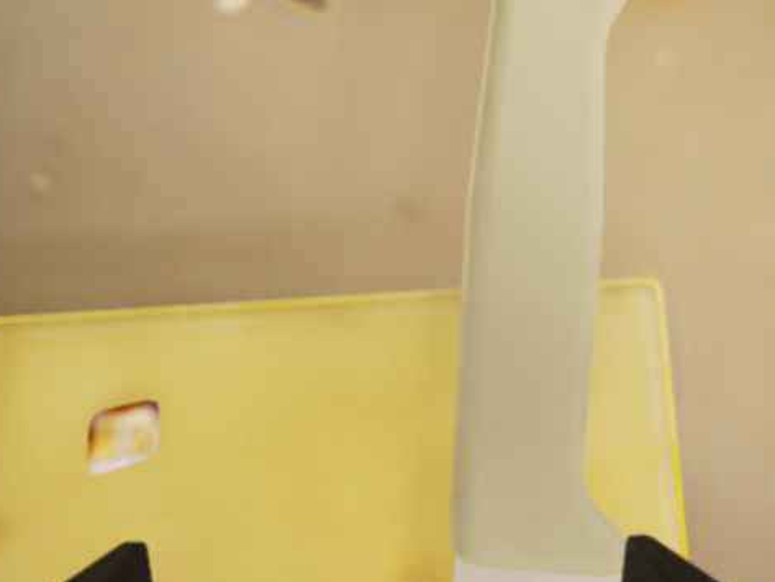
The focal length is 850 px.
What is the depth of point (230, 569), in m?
0.193
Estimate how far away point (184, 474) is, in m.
0.196
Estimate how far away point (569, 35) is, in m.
0.189
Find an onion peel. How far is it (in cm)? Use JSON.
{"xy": [131, 430], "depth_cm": 19.4}
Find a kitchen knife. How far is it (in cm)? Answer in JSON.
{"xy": [518, 551], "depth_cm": 17.3}
